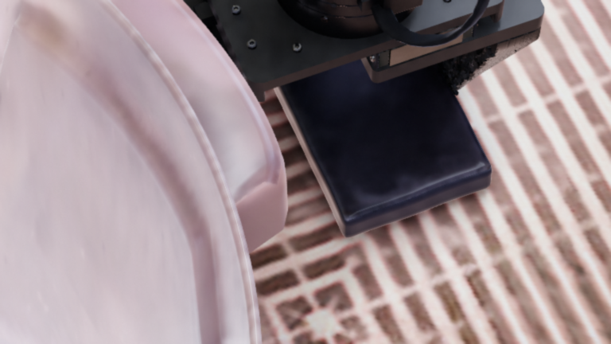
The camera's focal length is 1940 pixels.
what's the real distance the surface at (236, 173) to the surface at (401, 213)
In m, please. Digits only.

0.338

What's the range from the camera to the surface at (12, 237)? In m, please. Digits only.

0.587

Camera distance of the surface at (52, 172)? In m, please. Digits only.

0.539

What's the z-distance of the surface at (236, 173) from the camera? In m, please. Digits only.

0.440

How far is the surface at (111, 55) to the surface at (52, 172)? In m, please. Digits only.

0.076

